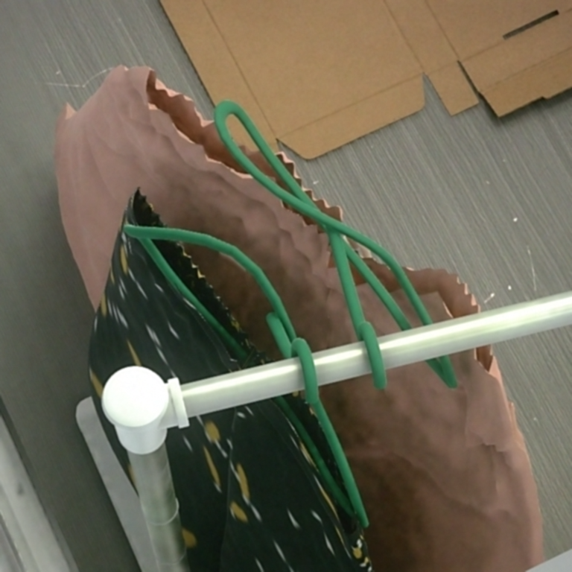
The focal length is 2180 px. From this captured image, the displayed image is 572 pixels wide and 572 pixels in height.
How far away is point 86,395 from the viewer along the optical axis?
5.316 ft

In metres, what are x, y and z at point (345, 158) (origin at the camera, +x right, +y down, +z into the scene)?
(0.046, -0.099, 1.683)

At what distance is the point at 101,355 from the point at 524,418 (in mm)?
348

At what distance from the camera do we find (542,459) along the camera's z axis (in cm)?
159.9

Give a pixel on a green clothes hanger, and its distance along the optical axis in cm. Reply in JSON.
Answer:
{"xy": [341, 251], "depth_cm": 110.3}

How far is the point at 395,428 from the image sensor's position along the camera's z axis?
4.019 feet

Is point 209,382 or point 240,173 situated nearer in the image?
point 209,382

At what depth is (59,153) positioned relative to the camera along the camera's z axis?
5.031 ft

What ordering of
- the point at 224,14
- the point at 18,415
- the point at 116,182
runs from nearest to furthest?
the point at 116,182, the point at 18,415, the point at 224,14

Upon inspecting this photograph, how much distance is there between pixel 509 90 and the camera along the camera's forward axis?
5.550 feet

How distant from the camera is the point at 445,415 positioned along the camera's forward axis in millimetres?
1180

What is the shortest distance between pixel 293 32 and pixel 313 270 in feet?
1.84

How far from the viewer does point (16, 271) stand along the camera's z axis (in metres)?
1.66

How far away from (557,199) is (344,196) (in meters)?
0.16

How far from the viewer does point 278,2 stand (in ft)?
5.67

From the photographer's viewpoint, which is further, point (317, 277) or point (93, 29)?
point (93, 29)

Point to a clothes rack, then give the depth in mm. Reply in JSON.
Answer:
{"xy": [162, 544], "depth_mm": 1283}

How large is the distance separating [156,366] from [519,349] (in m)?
0.40

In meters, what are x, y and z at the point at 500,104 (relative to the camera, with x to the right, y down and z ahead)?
(0.166, -0.140, 1.685)
